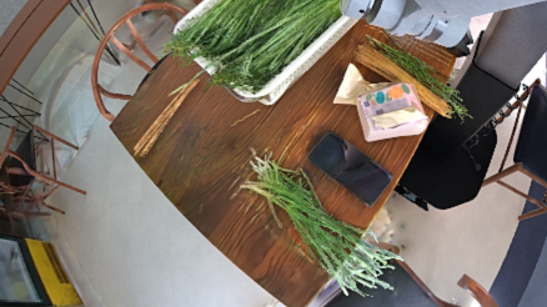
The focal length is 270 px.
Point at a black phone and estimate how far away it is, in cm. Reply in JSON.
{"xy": [337, 164], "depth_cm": 50.6}
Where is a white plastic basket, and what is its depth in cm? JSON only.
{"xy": [287, 74], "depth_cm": 48.3}
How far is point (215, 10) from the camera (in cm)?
58.6
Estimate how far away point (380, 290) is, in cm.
61.6
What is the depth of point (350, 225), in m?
0.458
